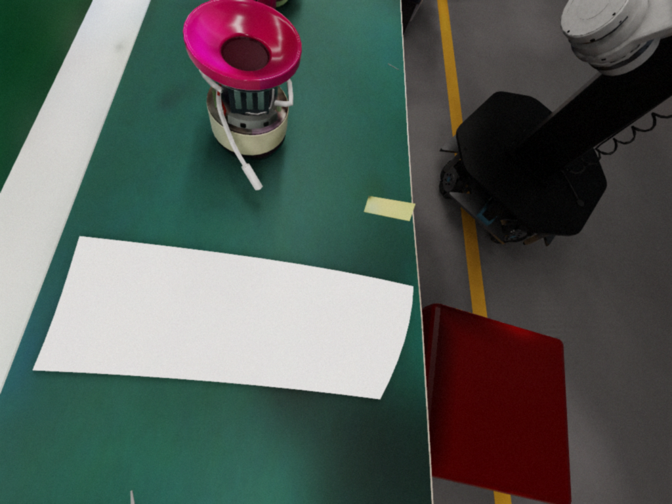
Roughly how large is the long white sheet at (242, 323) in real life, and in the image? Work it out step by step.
Actual size ≈ 25.5 cm
Endpoints: (58, 303), (404, 341)
Apparent size = √((404 − 58)² + (341 − 303)²) = 348 px
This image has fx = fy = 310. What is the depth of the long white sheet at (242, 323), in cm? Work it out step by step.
Distance = focal length × actual size ÷ apparent size = 310 × 25.5 ÷ 348 = 22.7 cm
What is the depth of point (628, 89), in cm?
75.2
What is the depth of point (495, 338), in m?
0.59
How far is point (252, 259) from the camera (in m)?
0.26
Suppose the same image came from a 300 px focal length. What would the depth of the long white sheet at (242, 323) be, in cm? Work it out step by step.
Distance = focal length × actual size ÷ apparent size = 300 × 25.5 ÷ 348 = 22.0 cm
